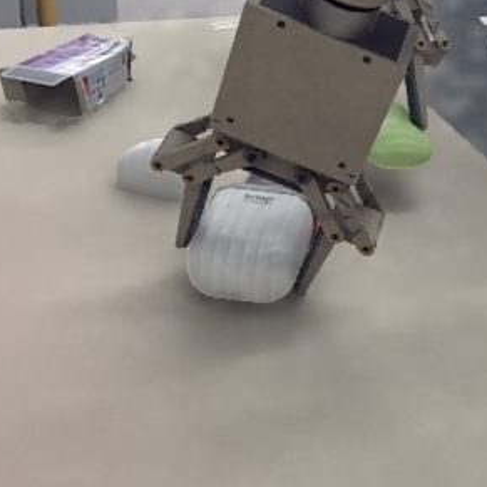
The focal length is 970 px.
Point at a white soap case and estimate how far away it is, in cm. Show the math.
Pixel: (235, 225)
Edge pixels: (201, 219), (301, 265)
Span in the image = sqrt((301 - 201)^2 + (265 - 219)^2) = 110 px
True span: about 6.5 cm
Distance from the camera = focal length * true span / span in the image = 970 * 6.5 / 110 = 57.3 cm
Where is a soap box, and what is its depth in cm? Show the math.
Pixel: (91, 62)
Edge pixels: (20, 100), (133, 54)
Span in the image = sqrt((133 - 20)^2 + (100 - 54)^2) = 122 px
True span: about 10.8 cm
Distance from the camera = focal length * true span / span in the image = 970 * 10.8 / 122 = 85.9 cm
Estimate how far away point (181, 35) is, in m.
1.013
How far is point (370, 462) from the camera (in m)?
0.455
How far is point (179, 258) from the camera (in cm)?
60.9
